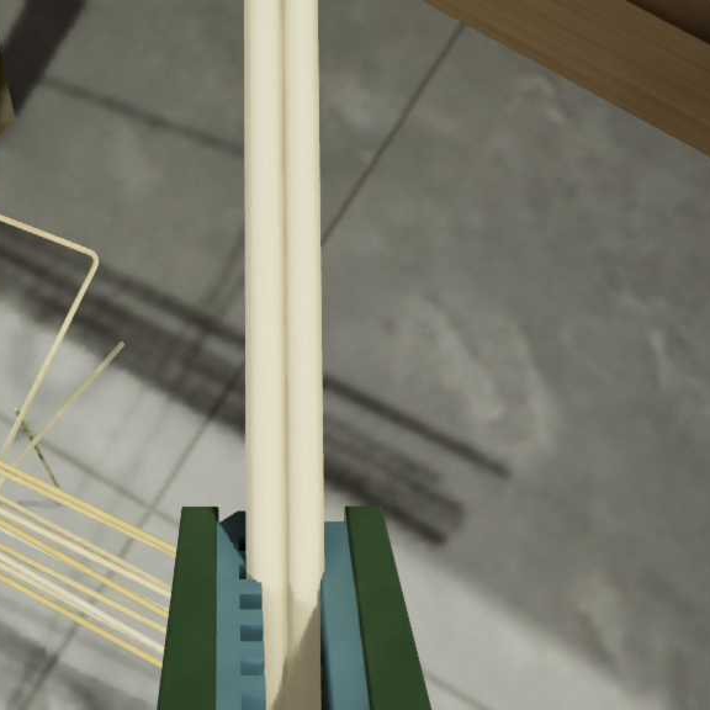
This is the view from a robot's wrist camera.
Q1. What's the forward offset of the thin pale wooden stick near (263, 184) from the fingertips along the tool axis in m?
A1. 0.014 meters.

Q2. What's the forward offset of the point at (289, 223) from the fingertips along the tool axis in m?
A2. 0.012 meters.

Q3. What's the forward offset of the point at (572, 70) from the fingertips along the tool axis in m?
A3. 0.337 meters.

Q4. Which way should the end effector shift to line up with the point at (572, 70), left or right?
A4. Right.

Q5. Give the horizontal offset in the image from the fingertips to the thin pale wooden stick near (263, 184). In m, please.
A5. 0.002 meters to the left.

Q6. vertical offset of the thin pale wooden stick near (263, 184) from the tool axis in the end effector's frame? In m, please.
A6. 0.040 meters up.

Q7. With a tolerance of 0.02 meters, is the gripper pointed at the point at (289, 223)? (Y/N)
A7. N.

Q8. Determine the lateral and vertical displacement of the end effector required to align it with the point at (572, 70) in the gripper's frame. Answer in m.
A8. 0.111 meters to the right, 0.061 meters down.

